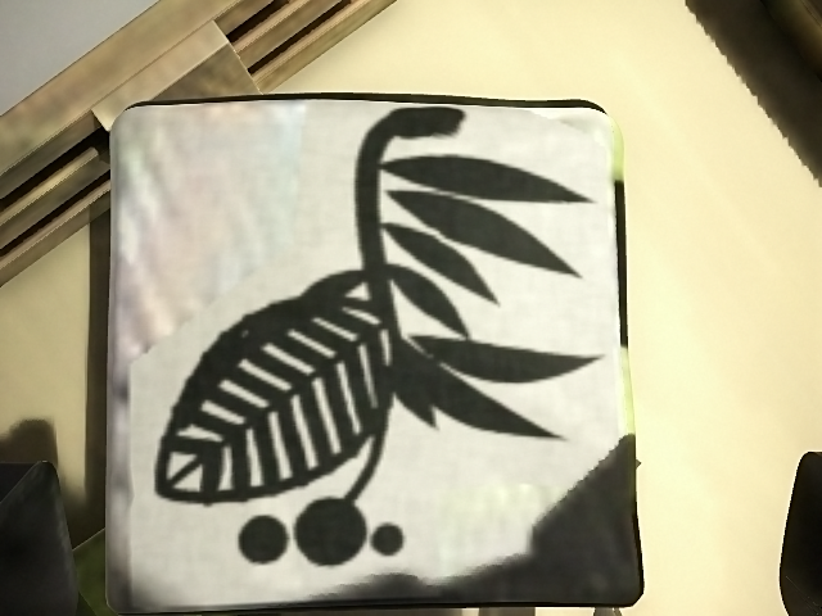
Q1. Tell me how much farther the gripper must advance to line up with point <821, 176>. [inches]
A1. About 4.1 in.

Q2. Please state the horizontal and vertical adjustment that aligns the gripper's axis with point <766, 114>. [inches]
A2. Right: 3.5 in / up: 1.5 in.

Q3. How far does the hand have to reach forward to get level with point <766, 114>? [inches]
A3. About 4.3 in.

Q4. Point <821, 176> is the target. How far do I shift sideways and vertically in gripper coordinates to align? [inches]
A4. Right: 4.0 in / up: 0.9 in.

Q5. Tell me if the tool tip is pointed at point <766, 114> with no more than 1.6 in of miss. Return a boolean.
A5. False

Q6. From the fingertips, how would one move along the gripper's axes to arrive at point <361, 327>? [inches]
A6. Left: 0.4 in / up: 0.6 in / forward: 0.6 in.

